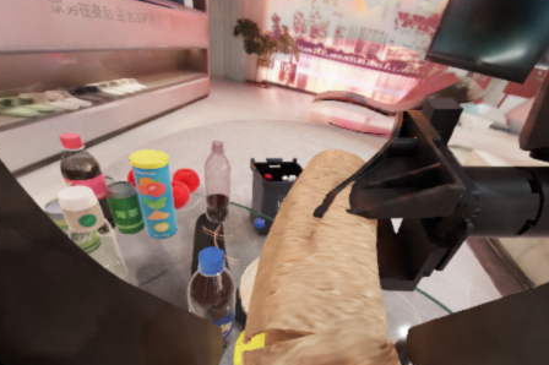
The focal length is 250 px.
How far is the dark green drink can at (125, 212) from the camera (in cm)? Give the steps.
Actual size ≈ 12.3 cm
Edges: (118, 181), (131, 233)
Size in pixels = √((131 − 118)² + (233 − 181)²) = 54 px
Depth = focal length × actual size ÷ size in pixels = 250 × 12.3 ÷ 54 = 56.9 cm
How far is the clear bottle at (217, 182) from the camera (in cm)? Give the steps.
Actual size ≈ 21.4 cm
Edges: (217, 140), (217, 222)
Size in pixels = 222 − 140 = 82 px
Depth = focal length × actual size ÷ size in pixels = 250 × 21.4 ÷ 82 = 65.2 cm
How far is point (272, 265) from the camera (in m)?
0.13
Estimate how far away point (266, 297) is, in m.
0.12
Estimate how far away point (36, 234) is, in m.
0.03
